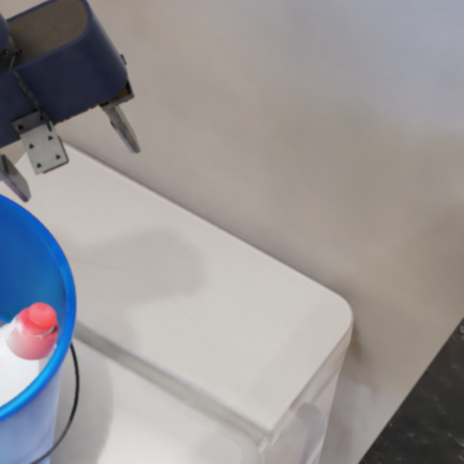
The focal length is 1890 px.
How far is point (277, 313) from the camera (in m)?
1.863
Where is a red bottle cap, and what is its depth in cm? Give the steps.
Position in the image: (42, 314)
Edges: (14, 318), (54, 345)
Span in pixels = sqrt((54 - 14)**2 + (345 - 318)**2) = 48 px
Real span ~ 4.0 cm
Distance = focal length * real span / span in pixels = 1890 * 4.0 / 48 = 157.5 cm
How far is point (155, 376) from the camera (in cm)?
184.0
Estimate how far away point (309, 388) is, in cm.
183.2
